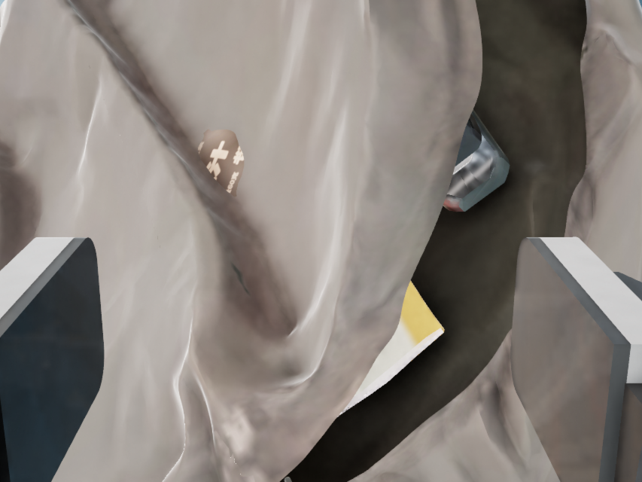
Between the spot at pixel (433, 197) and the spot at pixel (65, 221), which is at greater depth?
The spot at pixel (65, 221)
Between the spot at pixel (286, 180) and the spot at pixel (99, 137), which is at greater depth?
The spot at pixel (99, 137)
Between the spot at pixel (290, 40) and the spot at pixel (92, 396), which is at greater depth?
The spot at pixel (290, 40)
